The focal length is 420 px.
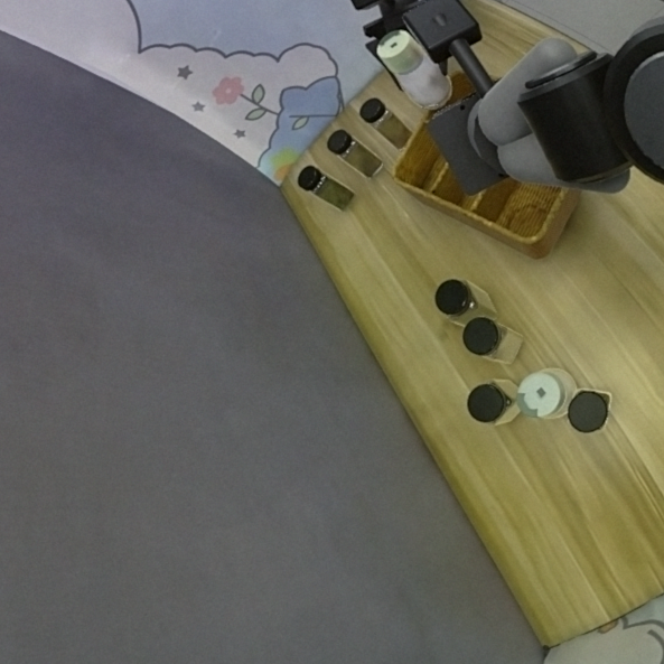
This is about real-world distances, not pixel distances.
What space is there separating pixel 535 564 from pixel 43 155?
30.99 inches

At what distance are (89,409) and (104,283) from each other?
0.447ft

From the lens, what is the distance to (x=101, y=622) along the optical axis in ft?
0.572

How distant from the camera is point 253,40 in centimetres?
59.0

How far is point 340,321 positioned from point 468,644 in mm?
479

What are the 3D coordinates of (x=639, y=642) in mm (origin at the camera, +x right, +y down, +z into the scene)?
(324, 353, 278)

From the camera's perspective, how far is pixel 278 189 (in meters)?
0.834

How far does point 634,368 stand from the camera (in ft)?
1.329

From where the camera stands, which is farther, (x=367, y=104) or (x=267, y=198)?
(x=267, y=198)

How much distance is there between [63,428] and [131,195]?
33.2 cm

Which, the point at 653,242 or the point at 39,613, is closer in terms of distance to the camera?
the point at 39,613

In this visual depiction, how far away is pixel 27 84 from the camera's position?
0.416 m

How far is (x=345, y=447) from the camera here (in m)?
0.449

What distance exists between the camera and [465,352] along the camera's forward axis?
1.813ft

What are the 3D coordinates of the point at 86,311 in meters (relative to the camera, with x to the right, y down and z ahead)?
(-0.211, -0.014, 0.316)

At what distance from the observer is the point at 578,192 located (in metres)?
0.444

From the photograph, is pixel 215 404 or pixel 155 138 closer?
pixel 215 404
